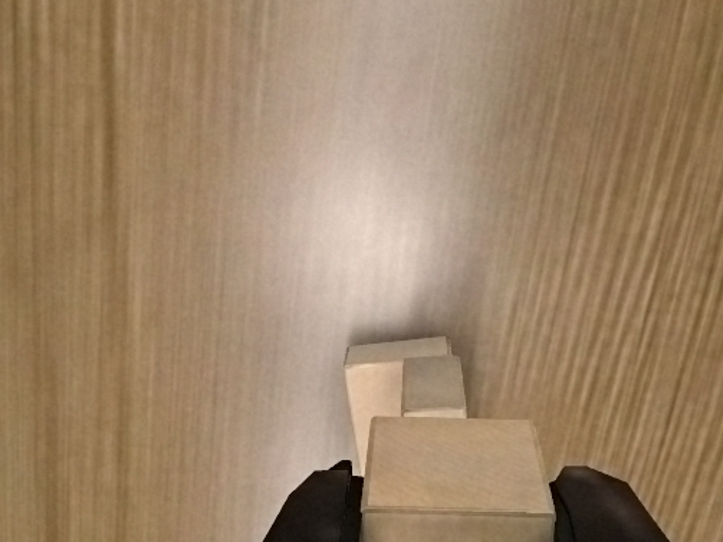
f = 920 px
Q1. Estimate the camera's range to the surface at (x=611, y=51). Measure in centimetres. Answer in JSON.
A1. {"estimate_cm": 22.7}

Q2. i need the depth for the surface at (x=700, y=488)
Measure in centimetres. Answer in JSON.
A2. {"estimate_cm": 26.4}

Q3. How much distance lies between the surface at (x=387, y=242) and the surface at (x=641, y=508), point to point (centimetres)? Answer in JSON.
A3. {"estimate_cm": 12.0}

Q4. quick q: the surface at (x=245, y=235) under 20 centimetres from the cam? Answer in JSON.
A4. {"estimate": false}

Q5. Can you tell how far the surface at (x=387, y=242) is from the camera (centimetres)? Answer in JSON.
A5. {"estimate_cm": 24.6}

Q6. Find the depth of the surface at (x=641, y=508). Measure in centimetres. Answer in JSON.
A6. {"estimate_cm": 14.1}

